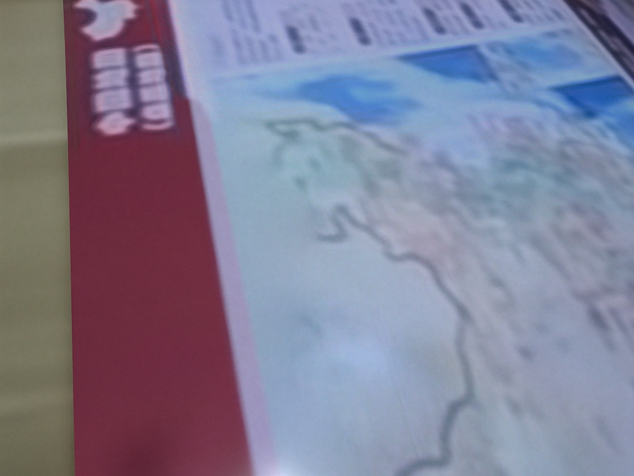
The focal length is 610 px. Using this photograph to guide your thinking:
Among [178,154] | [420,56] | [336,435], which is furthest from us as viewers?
[420,56]

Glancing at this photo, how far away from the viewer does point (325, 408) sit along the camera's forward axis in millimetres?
126

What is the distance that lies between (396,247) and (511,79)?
7.8 cm

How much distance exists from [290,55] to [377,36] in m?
0.031

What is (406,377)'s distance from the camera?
13.1 cm

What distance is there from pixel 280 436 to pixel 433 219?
68 mm

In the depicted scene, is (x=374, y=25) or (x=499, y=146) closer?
(x=499, y=146)

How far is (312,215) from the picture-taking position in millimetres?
156

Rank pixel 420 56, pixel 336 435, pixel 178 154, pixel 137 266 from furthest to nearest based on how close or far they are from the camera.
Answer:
pixel 420 56
pixel 178 154
pixel 137 266
pixel 336 435

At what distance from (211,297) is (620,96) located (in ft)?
0.458

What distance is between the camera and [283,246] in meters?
0.150

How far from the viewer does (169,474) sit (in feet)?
0.385

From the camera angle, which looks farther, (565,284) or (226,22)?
(226,22)

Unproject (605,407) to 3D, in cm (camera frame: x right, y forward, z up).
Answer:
(6.1, 12.8, -3.6)

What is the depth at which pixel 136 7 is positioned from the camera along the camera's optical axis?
8.16 inches

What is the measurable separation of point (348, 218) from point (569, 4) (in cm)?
12.9

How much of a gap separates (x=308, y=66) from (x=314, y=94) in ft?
0.044

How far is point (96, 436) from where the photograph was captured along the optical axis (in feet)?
0.397

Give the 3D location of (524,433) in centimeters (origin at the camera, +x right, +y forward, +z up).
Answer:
(4.2, 12.4, -4.0)

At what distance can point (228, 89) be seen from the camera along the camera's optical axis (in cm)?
18.4

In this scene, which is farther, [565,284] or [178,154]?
[178,154]

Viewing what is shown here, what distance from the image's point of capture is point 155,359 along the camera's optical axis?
0.131m

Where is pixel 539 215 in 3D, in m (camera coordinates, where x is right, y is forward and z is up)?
(0.058, 0.159, 0.006)
